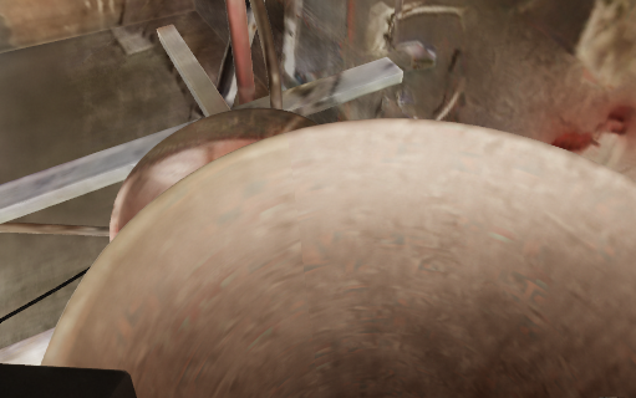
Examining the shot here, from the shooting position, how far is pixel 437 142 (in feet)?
0.993

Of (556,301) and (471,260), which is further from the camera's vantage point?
(471,260)

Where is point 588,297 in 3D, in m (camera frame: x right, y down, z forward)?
(0.179, 0.065, 0.310)

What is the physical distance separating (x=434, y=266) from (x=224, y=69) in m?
1.390

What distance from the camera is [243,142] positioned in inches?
22.77

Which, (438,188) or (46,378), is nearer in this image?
(46,378)

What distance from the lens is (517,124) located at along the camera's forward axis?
1.161 meters

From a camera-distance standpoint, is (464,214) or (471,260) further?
(471,260)

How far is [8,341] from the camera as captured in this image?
5.311 feet

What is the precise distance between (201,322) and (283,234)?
82mm

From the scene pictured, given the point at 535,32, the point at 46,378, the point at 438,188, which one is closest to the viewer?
the point at 46,378

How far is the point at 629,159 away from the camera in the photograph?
0.941 meters

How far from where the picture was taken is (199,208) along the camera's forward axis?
0.276 metres

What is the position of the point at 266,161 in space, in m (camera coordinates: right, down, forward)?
(-0.032, -0.024, 0.292)

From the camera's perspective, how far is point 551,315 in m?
0.343

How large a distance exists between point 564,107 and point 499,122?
0.643 feet

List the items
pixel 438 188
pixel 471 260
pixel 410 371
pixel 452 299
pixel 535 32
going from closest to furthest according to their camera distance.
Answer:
pixel 438 188, pixel 471 260, pixel 452 299, pixel 410 371, pixel 535 32

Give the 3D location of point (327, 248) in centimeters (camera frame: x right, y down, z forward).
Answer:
(0.8, 3.9, 36.9)

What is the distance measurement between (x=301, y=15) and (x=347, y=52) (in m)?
0.354

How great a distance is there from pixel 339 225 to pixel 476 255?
108 mm

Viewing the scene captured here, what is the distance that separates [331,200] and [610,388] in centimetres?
22.6

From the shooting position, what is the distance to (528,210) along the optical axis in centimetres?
31.0

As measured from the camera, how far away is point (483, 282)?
1.224ft
